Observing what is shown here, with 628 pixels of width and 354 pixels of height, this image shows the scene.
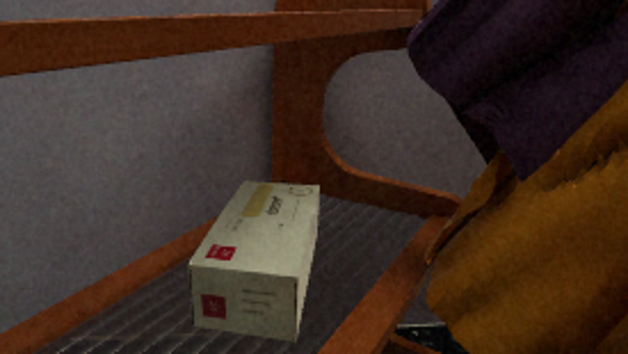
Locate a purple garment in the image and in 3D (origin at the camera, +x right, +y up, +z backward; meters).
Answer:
(514,92), at (0.083, 0.037, -0.226)

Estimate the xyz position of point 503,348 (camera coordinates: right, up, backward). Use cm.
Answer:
(7.4, -7.3, -21.2)

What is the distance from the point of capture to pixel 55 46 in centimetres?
8.8

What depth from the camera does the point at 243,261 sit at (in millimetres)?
203

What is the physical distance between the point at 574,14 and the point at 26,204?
0.403 metres

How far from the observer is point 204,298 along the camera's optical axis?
20.3 centimetres

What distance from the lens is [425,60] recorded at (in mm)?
225

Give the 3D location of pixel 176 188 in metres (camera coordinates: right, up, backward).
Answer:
(-0.129, -0.011, -0.393)

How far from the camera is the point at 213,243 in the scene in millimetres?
217

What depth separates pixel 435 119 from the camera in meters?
0.426

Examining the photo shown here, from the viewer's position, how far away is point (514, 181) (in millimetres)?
251

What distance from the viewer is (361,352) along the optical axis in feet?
0.654

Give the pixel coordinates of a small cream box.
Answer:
(245, 282)
